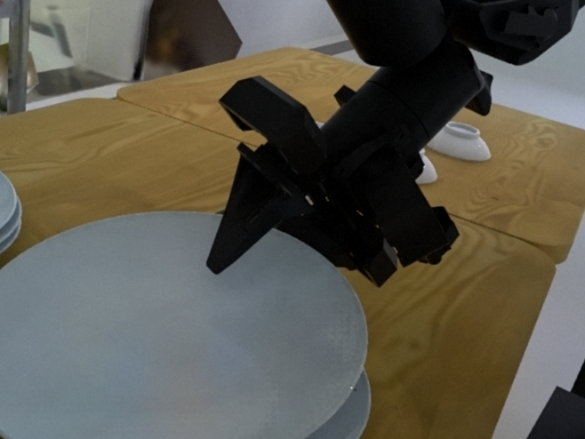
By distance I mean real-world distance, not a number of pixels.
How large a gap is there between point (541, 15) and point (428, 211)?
5.76 inches

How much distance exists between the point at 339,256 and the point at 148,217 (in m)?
0.136

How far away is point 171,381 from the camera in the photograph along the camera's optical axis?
0.428 metres

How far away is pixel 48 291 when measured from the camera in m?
0.477

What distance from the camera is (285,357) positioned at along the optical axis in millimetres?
445

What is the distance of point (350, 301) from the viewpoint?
47.3 cm

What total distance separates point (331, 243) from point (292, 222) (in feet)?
0.116

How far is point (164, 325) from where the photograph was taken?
468mm

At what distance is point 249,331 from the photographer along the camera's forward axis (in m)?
0.467

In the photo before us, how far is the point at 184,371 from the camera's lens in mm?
436

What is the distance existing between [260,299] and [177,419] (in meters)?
0.111

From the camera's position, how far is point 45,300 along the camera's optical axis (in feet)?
1.546

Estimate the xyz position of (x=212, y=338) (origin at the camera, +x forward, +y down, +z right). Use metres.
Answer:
(0.461, 0.071, -0.048)

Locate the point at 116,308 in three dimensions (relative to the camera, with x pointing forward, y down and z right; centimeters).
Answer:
(47.8, 5.6, -10.9)

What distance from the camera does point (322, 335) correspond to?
457 millimetres

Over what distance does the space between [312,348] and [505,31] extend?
219 mm

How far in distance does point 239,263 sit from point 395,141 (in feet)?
0.426

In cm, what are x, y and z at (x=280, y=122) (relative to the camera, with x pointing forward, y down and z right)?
(42.0, -5.2, -0.7)
